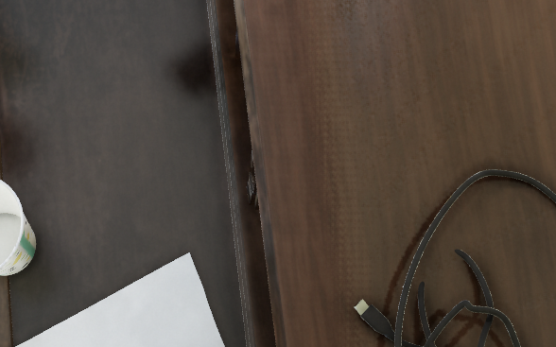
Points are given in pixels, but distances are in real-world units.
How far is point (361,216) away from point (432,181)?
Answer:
Approx. 56 mm.
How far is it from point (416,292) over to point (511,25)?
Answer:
Approx. 209 mm.
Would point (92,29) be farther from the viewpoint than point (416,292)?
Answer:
Yes.
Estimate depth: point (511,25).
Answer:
Approx. 695 mm.
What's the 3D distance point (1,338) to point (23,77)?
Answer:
Approx. 262 mm.
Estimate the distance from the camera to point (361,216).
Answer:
Approx. 655 mm.
